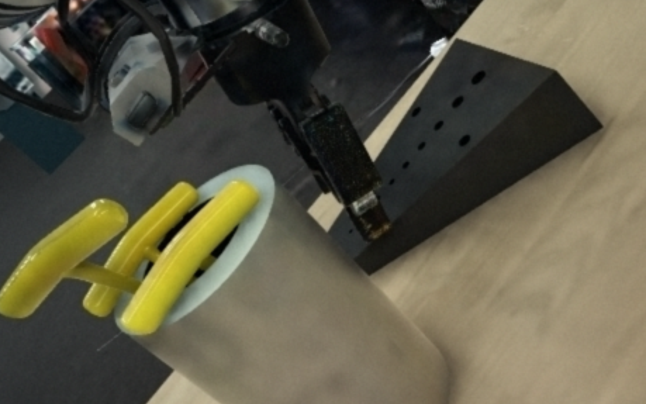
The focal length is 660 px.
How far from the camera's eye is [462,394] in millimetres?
354

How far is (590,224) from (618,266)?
0.04 m

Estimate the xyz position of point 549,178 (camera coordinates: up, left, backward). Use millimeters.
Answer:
(15, -145, -425)

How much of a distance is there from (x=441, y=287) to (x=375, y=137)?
217 millimetres

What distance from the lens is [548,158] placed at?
43.4 cm

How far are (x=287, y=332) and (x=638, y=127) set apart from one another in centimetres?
26.1

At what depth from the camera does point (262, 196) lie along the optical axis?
297 millimetres

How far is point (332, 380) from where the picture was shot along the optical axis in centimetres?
30.4

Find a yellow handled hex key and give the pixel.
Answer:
(221,214)

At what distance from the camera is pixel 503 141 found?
1.416 ft

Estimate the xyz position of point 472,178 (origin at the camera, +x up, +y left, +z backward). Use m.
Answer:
(0.016, -0.099, -0.441)

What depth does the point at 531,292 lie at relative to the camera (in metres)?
0.37

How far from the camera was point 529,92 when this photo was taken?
42.2 cm

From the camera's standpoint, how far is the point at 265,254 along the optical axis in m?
0.28

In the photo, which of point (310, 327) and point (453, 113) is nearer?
point (310, 327)

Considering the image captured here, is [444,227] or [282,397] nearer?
[282,397]

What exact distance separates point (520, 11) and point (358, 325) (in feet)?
1.29

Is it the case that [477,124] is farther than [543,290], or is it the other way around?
[477,124]
